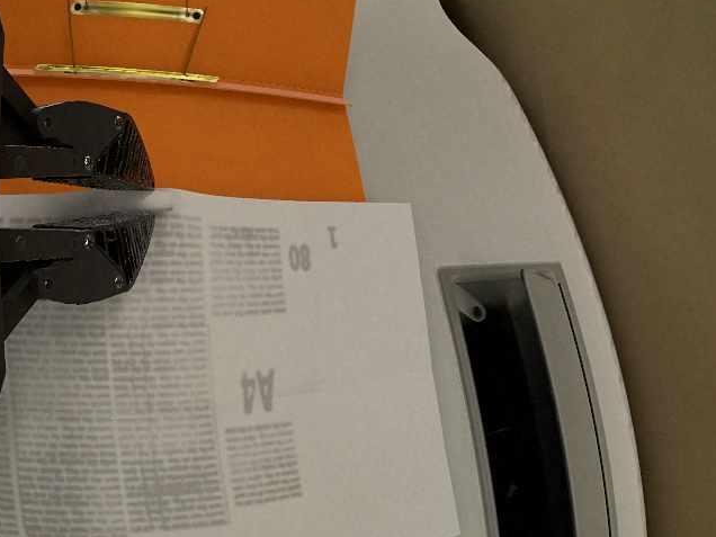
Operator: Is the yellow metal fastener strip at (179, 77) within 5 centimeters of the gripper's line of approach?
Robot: Nope.
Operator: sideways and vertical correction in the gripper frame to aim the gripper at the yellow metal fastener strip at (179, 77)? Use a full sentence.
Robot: Aligning the claw with the yellow metal fastener strip at (179, 77) in the end effector's frame takes 1.8 centimeters to the left and 8.7 centimeters up.
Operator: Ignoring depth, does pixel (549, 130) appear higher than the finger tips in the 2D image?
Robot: Yep.
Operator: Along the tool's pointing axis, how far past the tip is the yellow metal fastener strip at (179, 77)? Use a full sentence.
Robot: The forward offset of the yellow metal fastener strip at (179, 77) from the gripper's fingertips along the tool axis is 8.5 centimeters.
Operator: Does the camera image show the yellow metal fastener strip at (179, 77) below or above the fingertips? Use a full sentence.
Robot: The yellow metal fastener strip at (179, 77) appears above the fingertips in the camera image.
